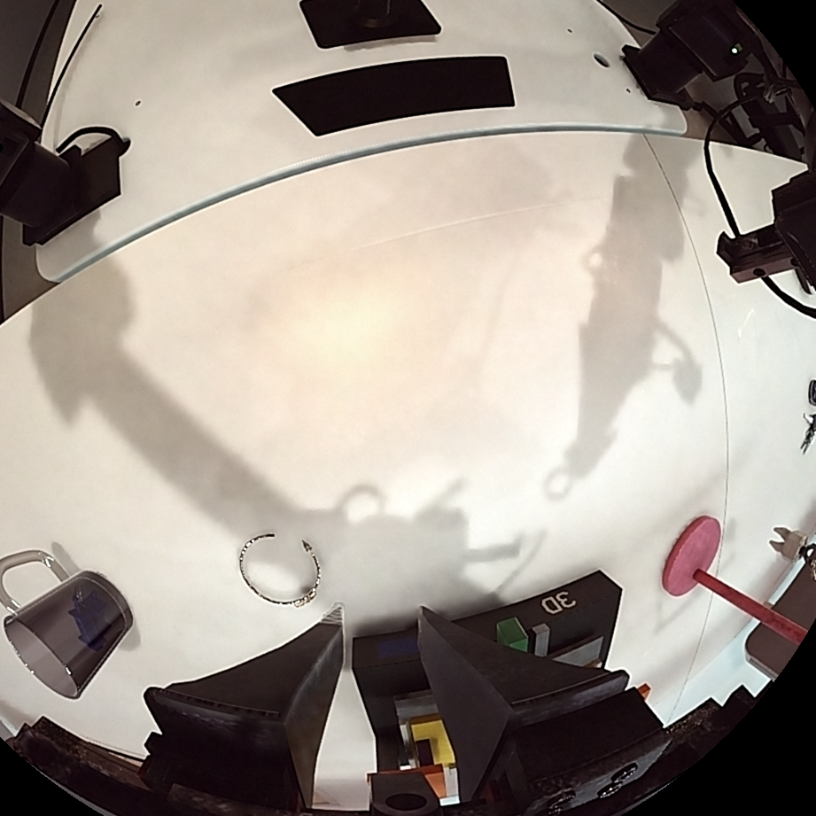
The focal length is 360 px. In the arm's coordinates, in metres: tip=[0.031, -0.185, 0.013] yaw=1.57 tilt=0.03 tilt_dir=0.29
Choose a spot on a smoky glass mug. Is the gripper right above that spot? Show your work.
Smoky glass mug: pixel (62, 633)
Going straight down, the gripper lands at: (372, 515)
Gap right in the picture ≈ -0.203 m
Gap up in the picture ≈ -0.084 m
Picture right, in the arm's axes = (cos(yaw), sin(yaw)) = (cos(1.57), sin(1.57)) = (0.001, 1.000)
Picture up, in the arm's axes = (-sin(yaw), cos(yaw)) = (-1.000, 0.001)
Move = gap right × picture right + gap up × picture up = -0.203 × (0.001, 1.000) + (-0.084) × (-1.000, 0.001) = (0.084, -0.203) m
Target = tip + move = (0.031, -0.185) + (0.084, -0.203) = (0.115, -0.388) m
Distance to move = √(0.084² + (-0.203)²) = 0.220 m
Lined up (within 0.02 m)? 0.220 ≥ 0.02, so no
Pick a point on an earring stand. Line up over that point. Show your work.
Earring stand: pixel (693, 557)
Going straight down, the gripper lands at: (372, 515)
Gap right in the picture ≈ 0.303 m
Gap up in the picture ≈ -0.087 m
Picture right, in the arm's axes = (cos(yaw), sin(yaw)) = (cos(1.57), sin(1.57)) = (0.001, 1.000)
Picture up, in the arm's axes = (-sin(yaw), cos(yaw)) = (-1.000, 0.001)
Move = gap right × picture right + gap up × picture up = 0.303 × (0.001, 1.000) + (-0.087) × (-1.000, 0.001) = (0.087, 0.303) m
Target = tip + move = (0.031, -0.185) + (0.087, 0.303) = (0.118, 0.118) m
Distance to move = √(0.087² + 0.303²) = 0.315 m
Lined up before the move (within 0.02 m)? 0.315 ≥ 0.02, so no
